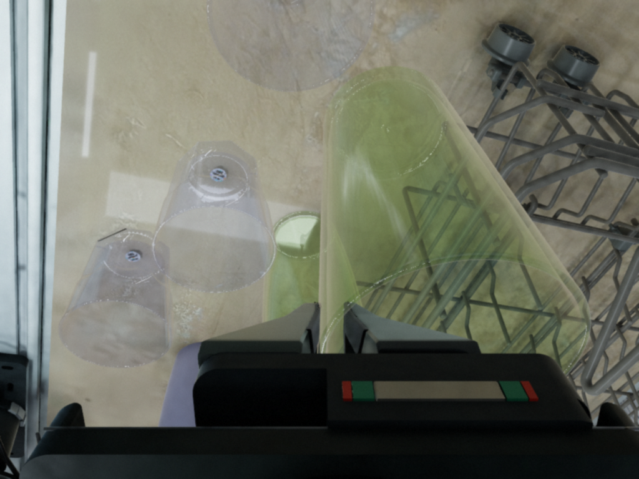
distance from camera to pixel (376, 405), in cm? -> 9.7
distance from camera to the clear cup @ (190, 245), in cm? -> 42.7
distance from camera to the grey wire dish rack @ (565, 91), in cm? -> 33.8
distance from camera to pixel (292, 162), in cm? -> 45.1
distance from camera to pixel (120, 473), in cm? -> 8.9
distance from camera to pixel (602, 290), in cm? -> 60.3
